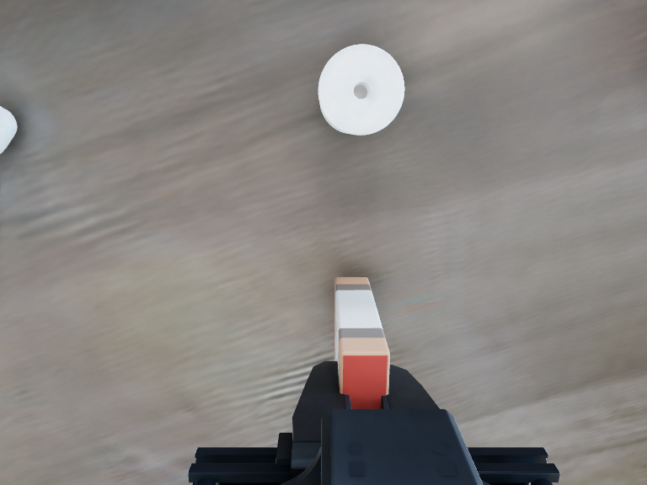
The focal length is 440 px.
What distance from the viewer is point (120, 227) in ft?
0.690

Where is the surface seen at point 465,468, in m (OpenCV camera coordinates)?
(0.025, 0.041, 0.078)

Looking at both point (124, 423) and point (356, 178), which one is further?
point (124, 423)

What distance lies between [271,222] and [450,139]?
0.299ft

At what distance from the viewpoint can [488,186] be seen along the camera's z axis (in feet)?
0.670

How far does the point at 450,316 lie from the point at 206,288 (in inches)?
4.85

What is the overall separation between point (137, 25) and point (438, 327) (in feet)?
0.648

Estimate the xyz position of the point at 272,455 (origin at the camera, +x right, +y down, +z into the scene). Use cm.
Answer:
(-1.4, 6.1, 12.4)

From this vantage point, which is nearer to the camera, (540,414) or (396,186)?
(396,186)

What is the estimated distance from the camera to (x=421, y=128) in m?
0.198

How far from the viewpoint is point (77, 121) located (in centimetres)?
19.8

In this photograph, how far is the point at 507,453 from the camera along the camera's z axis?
124mm

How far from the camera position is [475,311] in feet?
0.723

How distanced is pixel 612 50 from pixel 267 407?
236 mm

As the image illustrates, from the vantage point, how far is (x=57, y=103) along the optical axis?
0.643 ft

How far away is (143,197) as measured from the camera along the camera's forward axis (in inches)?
8.13
